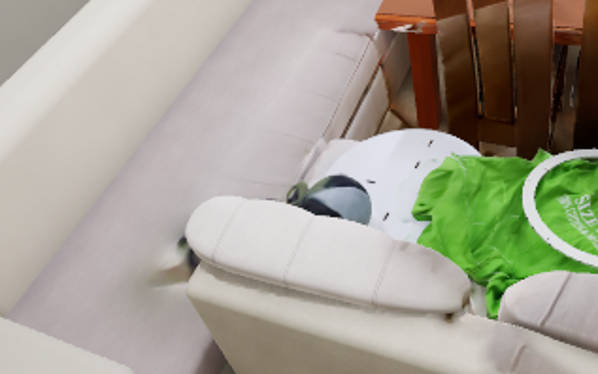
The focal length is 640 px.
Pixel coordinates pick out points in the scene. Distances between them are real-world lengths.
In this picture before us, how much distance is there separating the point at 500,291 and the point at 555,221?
0.27 metres

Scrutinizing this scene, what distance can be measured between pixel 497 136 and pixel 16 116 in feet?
4.87

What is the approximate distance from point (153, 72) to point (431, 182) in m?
1.04

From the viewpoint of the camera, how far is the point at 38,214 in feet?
6.08

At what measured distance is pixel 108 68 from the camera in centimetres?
197.1

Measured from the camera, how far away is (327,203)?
159.5 cm

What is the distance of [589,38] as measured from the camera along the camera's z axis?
1.69 meters

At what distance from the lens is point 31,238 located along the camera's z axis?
1.85m

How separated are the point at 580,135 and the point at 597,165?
1.361ft

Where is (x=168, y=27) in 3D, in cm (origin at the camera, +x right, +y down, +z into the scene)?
(-45.0, -55.2, 218.4)

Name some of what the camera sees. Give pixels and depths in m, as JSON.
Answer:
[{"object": "dining chair", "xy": [481, 59], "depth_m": 1.900}, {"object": "circular frame ring", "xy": [534, 221], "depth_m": 1.533}]

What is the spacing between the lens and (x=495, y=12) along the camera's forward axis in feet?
5.61

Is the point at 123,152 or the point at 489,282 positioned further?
the point at 123,152

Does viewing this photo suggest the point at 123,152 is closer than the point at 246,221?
No

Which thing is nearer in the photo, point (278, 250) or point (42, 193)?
point (278, 250)

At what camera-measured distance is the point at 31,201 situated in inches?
71.61

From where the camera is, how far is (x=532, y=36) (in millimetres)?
1727

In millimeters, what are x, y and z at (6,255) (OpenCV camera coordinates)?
(-794, 183, 1787)
